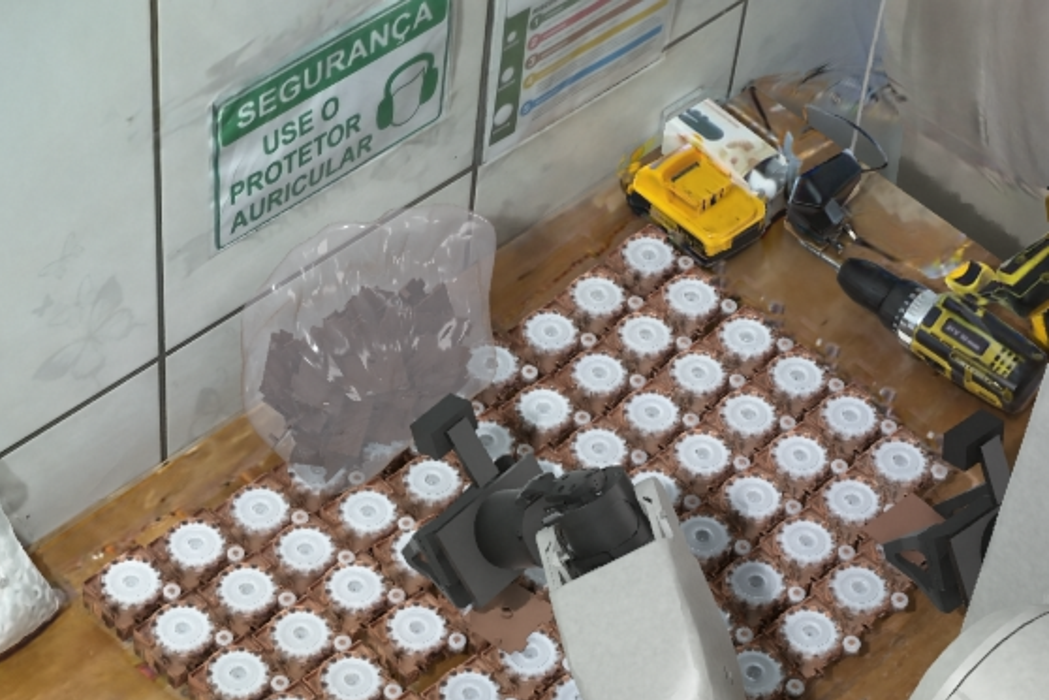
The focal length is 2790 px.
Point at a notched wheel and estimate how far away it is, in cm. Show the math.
Location: (805, 638)
Edges: (799, 610), (823, 660)
Size in the image = √((823 - 799)² + (660 - 610)²) = 55 px
Actual size ≈ 4.4 cm
Depth = focal length · actual size / size in the image = 2790 · 4.4 / 55 = 223.2 cm
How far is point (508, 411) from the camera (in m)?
2.25
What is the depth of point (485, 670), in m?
2.07
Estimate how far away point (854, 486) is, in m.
2.21
